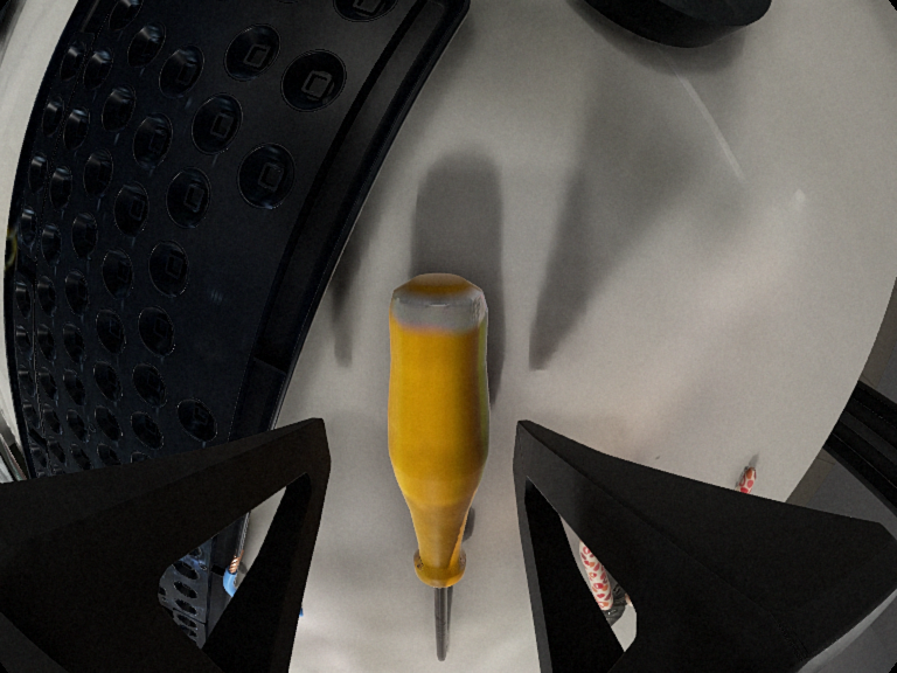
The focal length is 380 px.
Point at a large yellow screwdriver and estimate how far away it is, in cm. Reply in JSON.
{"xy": [438, 480], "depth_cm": 8.0}
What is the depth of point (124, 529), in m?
0.024
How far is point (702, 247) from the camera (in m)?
0.086
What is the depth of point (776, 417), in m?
0.105
